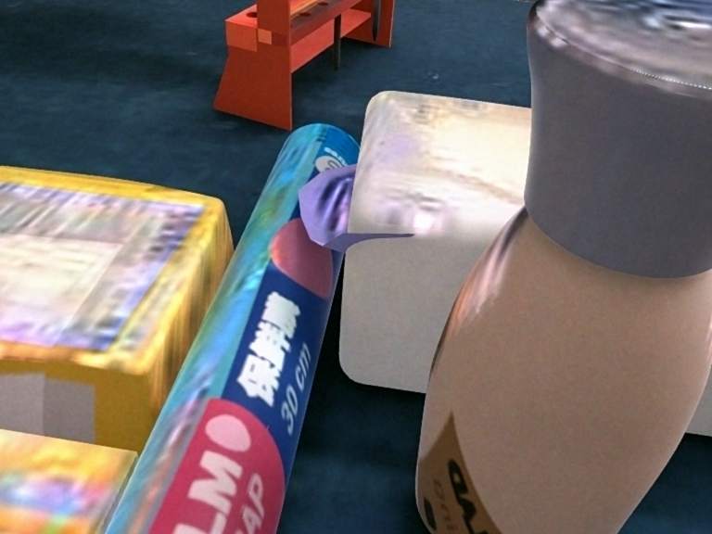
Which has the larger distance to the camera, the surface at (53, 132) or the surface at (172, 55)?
the surface at (172, 55)
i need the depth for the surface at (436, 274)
20.5 centimetres
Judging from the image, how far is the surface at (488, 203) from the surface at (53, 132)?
31.0 centimetres
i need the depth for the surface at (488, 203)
20.3 centimetres
